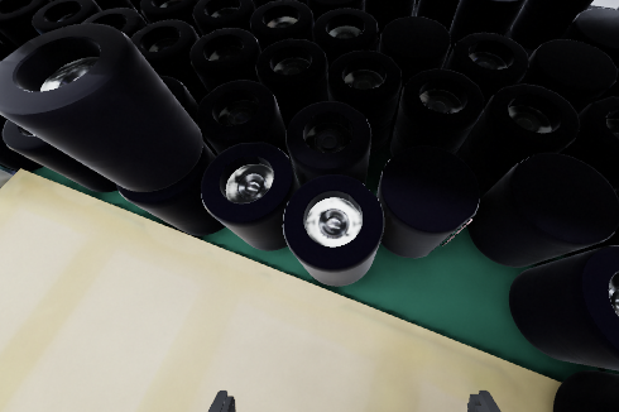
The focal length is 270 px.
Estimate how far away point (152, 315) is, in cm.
26.8
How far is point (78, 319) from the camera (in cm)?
26.9
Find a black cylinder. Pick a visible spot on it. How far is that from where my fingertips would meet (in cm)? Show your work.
Where the fingertips would meet: at (353, 409), depth ≈ 9.7 cm
Black cylinder: at (420, 178), depth ≈ 24.2 cm
Forward = object depth - fingertip depth = 24.2 - 9.7 = 14.5 cm
Right of the fingertips ≈ 6.8 cm
Down from the fingertips ≈ -8.7 cm
Total distance = sqrt(forward^2 + right^2 + down^2) = sqrt(14.5^2 + 6.8^2 + (-8.7)^2) = 18.2 cm
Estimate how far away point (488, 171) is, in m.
0.312
